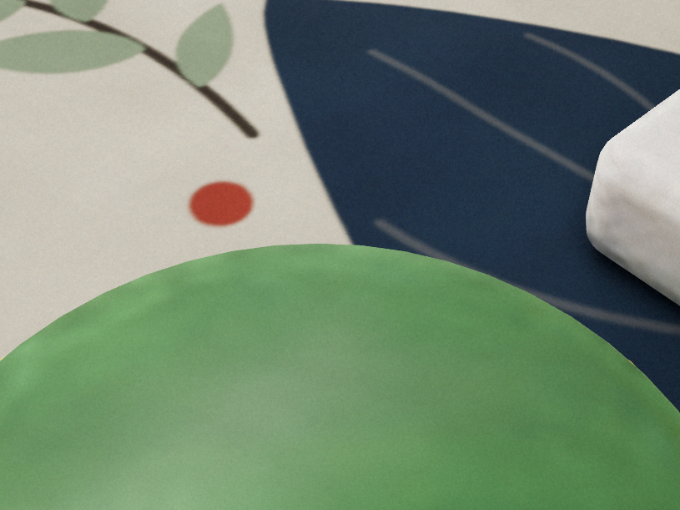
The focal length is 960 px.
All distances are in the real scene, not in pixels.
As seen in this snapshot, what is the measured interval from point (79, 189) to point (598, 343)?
0.168 m

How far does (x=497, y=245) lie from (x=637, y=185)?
36 mm

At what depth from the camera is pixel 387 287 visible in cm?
7.9

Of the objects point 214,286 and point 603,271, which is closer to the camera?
point 214,286

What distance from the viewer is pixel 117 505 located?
2.43 inches

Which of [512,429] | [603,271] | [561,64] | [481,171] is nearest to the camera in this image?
[512,429]

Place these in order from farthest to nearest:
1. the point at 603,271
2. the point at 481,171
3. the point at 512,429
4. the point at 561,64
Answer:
the point at 561,64, the point at 481,171, the point at 603,271, the point at 512,429

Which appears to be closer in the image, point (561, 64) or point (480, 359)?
point (480, 359)

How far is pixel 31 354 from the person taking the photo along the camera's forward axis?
76 millimetres

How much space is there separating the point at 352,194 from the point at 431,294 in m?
0.145

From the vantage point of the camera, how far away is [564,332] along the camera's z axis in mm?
78

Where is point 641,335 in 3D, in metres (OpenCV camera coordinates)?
(0.062, 0.016, 0.194)

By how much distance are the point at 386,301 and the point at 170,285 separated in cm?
1.8

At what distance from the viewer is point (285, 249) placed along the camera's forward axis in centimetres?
8.5

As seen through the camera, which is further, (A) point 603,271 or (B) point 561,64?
(B) point 561,64

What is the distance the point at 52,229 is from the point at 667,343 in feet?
0.439

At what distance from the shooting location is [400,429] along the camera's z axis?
0.065 meters

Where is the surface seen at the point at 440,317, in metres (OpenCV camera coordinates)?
(0.008, 0.005, 0.076)

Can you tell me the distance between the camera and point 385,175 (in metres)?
0.227

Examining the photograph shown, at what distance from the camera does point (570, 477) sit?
0.212 ft

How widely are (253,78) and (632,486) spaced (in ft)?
0.660

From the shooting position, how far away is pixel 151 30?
0.873ft

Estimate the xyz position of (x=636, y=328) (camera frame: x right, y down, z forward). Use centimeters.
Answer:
(6.1, 1.5, 19.6)
